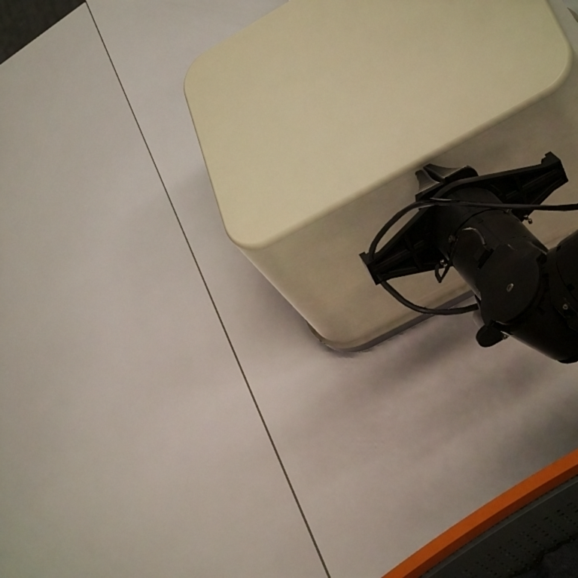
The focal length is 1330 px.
Query: The surface at (209, 126) is how far from the camera? Use meters.
Result: approximately 1.16 m
Query: What depth does the camera see the surface at (138, 172) at? Use meters.
Result: approximately 1.47 m
Query: Tell me which of the surface at (206, 293) and the surface at (502, 295) sits nearer to the lens.
Result: the surface at (502, 295)
